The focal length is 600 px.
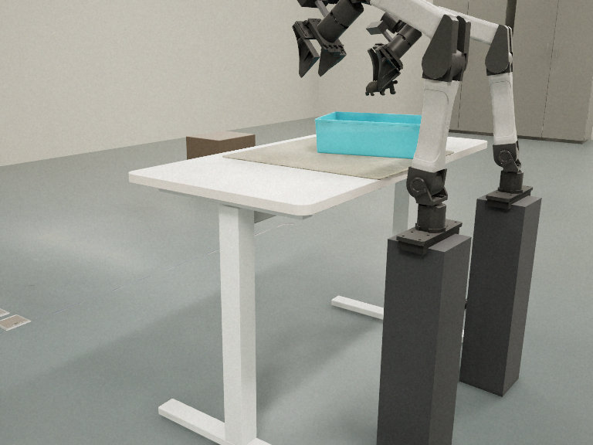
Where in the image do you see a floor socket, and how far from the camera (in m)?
(8, 324), 2.248 m

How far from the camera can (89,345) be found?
2.109 meters

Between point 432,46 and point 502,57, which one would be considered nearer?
point 432,46

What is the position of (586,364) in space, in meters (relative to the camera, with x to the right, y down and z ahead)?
(0.978, 0.478, 2.018)

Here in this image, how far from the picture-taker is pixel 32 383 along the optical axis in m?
1.870

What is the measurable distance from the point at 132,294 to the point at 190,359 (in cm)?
64.2

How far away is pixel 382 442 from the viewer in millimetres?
1501

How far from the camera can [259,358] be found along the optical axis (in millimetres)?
2031

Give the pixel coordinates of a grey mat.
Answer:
[367,167]

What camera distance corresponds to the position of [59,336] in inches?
85.57

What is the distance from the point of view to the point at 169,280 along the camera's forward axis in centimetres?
269.8

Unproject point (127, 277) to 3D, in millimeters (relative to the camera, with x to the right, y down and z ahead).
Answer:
(-774, 252, 2729)

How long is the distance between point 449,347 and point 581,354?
938 mm

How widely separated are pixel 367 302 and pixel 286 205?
1.381 m

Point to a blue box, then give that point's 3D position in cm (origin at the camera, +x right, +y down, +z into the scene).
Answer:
(404, 143), at (29.7, -21.8, 164.8)

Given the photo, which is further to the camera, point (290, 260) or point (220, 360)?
point (290, 260)

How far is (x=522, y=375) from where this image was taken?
1942 millimetres

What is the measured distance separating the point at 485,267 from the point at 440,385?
1.609ft

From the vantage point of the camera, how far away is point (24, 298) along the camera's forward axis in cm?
249.4

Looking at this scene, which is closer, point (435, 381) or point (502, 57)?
point (435, 381)
